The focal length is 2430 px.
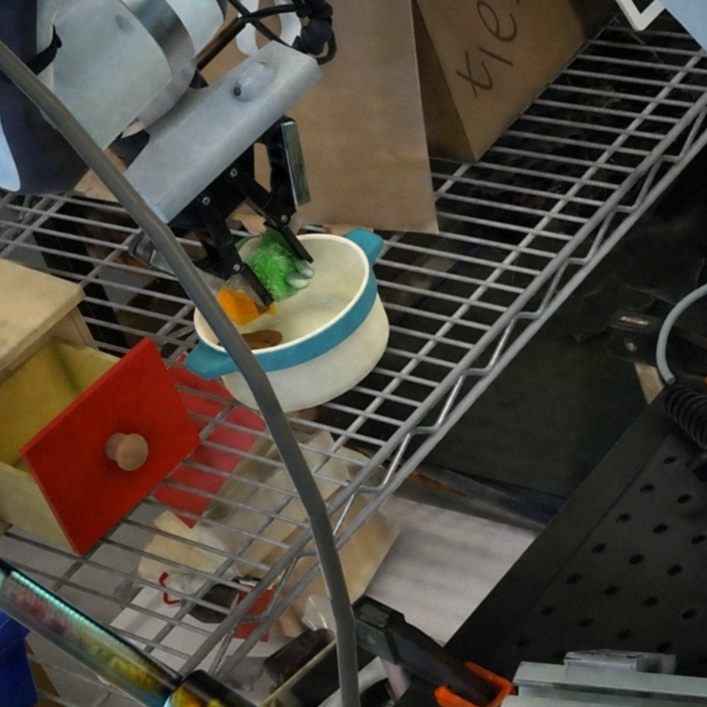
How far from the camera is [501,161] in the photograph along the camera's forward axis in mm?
2091

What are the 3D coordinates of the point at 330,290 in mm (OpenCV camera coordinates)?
(-16, -44, 1697)

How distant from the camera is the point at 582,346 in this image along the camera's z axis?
218.8 centimetres

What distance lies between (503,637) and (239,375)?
1.147ft

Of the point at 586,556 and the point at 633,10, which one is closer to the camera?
the point at 586,556

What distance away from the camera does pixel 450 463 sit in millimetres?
2122

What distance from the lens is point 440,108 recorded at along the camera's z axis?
177.4 centimetres

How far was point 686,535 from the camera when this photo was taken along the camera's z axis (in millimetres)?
1334

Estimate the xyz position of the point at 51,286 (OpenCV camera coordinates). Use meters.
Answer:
(-0.203, -0.045, 1.634)

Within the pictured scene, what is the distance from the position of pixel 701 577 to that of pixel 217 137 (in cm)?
39.7

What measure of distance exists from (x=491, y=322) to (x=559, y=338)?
73 mm

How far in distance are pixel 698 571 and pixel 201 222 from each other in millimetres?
438

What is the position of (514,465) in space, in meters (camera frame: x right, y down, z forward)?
(0.139, 0.097, 2.100)

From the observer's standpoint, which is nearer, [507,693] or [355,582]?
[507,693]

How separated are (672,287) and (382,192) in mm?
434

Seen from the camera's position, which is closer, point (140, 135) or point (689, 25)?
point (689, 25)

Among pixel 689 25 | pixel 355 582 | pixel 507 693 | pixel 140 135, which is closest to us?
pixel 689 25

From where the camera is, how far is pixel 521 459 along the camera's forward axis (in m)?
2.103

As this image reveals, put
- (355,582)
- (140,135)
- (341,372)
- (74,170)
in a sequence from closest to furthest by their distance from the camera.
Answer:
(74,170), (140,135), (341,372), (355,582)

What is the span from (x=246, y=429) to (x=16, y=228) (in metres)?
0.446

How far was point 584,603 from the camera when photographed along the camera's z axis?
131.8 cm

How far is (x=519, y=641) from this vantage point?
1311 mm

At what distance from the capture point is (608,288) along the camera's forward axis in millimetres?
2147
